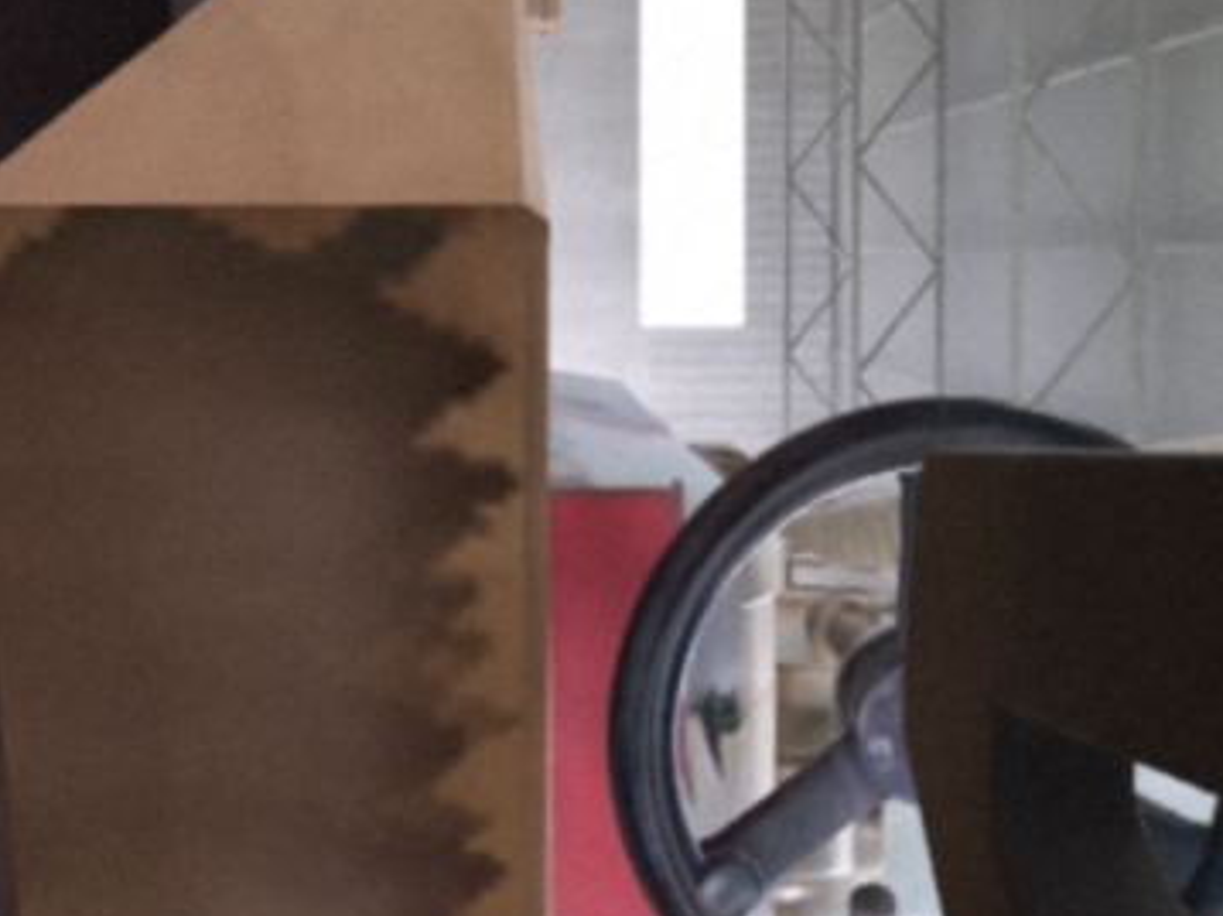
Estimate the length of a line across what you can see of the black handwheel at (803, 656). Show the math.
True size ≈ 19.3 cm
Edge pixels: (649, 904), (966, 397)
Apparent size = √((966 - 649)² + (904 - 397)²) = 598 px
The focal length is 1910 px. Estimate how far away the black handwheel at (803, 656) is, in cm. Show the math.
Distance = focal length · true size / apparent size = 1910 · 19.3 / 598 = 61.6 cm
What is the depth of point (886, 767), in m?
0.639
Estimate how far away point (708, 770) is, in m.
0.724
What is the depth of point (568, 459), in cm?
89.9
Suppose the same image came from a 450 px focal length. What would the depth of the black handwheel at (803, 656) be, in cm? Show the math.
Distance = focal length · true size / apparent size = 450 · 19.3 / 598 = 14.5 cm
